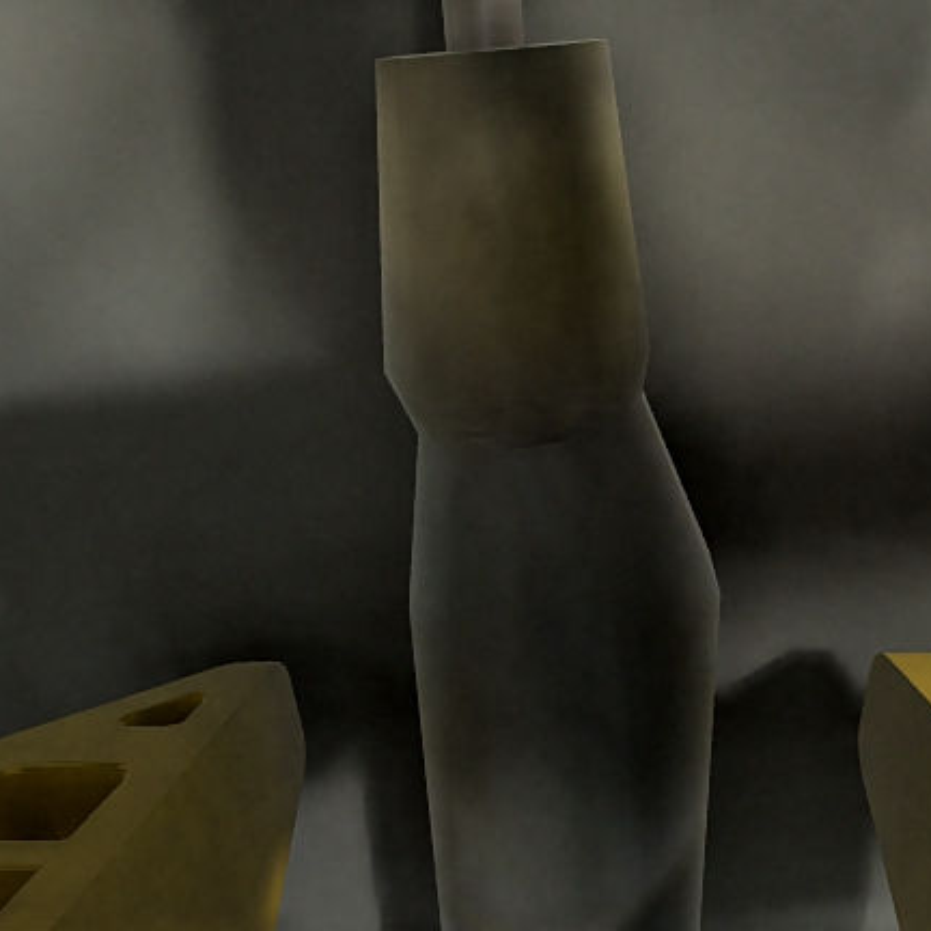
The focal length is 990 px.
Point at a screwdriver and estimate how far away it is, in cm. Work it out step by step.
Pixel: (529, 815)
Edges: (416, 481), (669, 455)
Apparent size = √((669 - 416)² + (481 - 455)²) = 254 px
Real size ≈ 1.9 cm
Distance from the camera = focal length · real size / apparent size = 990 · 1.9 / 254 = 7.4 cm
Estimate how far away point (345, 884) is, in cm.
12.1
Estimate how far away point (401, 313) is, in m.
0.067
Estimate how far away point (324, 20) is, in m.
0.073
